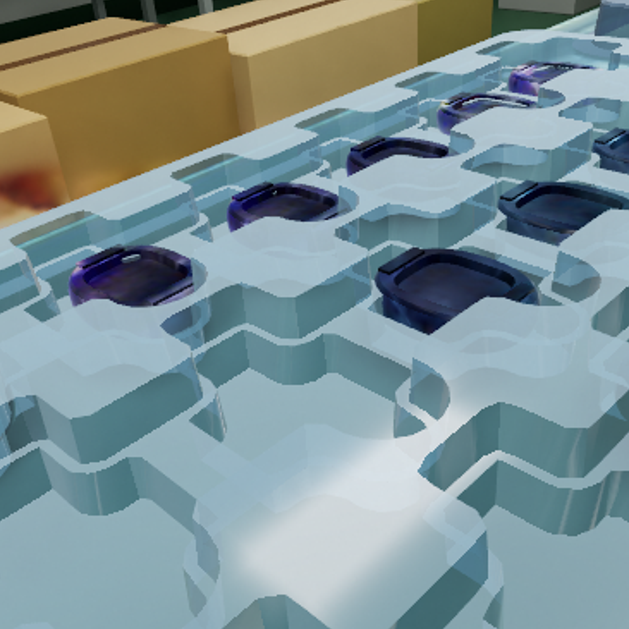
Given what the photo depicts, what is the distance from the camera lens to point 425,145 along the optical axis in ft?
0.67

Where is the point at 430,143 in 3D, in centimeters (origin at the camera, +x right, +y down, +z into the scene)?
(3.0, -4.5, 20.4)

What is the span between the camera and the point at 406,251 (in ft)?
0.50

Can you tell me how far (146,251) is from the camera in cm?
16.4

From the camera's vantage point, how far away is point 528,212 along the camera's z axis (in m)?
0.17

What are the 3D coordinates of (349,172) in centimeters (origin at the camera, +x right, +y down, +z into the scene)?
(0.9, -3.7, 20.1)

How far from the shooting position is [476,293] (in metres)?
0.14

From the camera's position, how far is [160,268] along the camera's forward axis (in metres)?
0.16

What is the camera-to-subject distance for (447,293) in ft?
0.47

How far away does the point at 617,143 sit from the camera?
0.644 feet

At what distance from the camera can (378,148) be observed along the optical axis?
20.7 centimetres

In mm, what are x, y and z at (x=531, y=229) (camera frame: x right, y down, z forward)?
(45, -18, 161)

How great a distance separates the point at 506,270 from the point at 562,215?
0.03m

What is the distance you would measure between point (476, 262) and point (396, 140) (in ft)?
0.24
